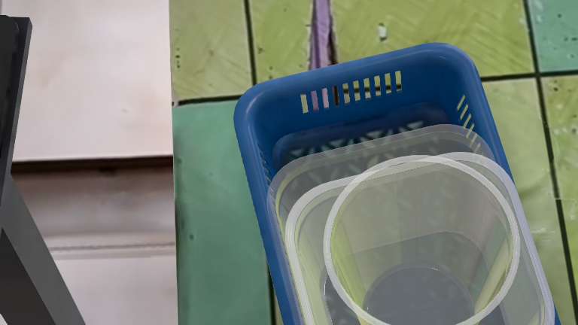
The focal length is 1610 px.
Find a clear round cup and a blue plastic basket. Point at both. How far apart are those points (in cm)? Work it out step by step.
Clear round cup: pixel (429, 235), depth ~ 98.5 cm
Blue plastic basket: pixel (424, 98), depth ~ 108.3 cm
Gap across the image ~ 8.7 cm
Depth gap = 108.3 - 98.5 = 9.8 cm
Distance = sqrt(gap across the image**2 + depth gap**2) = sqrt(8.7**2 + 9.8**2) = 13.1 cm
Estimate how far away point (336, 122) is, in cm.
108.2
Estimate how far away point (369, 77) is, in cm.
105.5
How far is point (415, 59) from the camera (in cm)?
105.1
